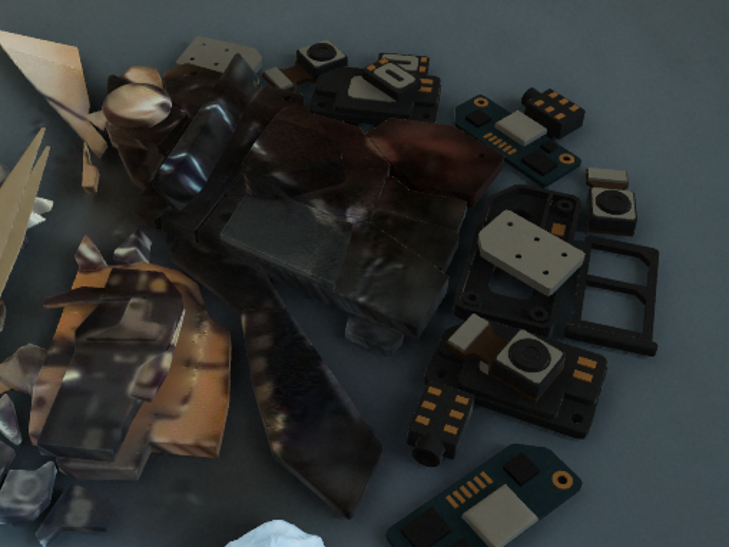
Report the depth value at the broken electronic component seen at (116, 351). About 164mm
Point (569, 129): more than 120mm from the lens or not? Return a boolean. True
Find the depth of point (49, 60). About 223mm
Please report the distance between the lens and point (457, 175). About 200mm
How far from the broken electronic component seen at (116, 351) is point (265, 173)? About 46mm
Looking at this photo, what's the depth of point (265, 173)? About 189mm
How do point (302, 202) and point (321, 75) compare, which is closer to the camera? Point (302, 202)
